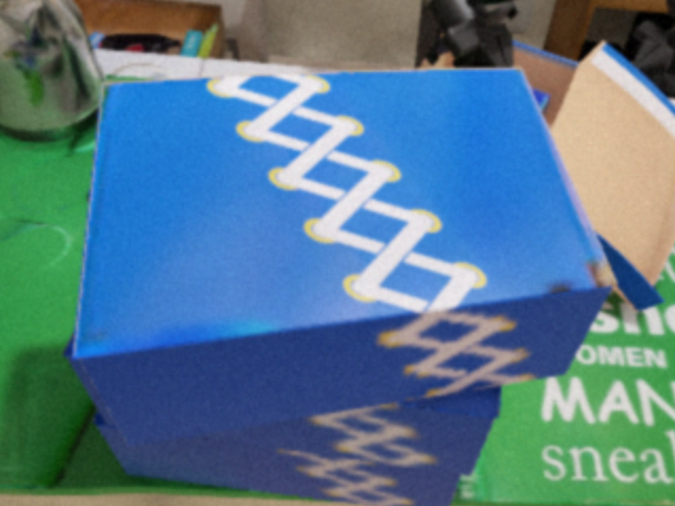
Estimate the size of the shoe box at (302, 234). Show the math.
Real size: about 31.8 cm
Edges: (80, 270), (575, 190)
Apparent size = sqrt((575 - 80)^2 + (270 - 190)^2) = 501 px
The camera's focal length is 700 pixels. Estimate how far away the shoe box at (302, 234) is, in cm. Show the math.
Depth = focal length * real size / apparent size = 700 * 31.8 / 501 = 44.4 cm
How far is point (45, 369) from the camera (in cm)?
74.1
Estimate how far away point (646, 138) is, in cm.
98.6
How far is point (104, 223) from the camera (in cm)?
42.5
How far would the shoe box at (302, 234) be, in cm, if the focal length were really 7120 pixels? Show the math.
Depth = focal length * real size / apparent size = 7120 * 31.8 / 501 = 451.9 cm
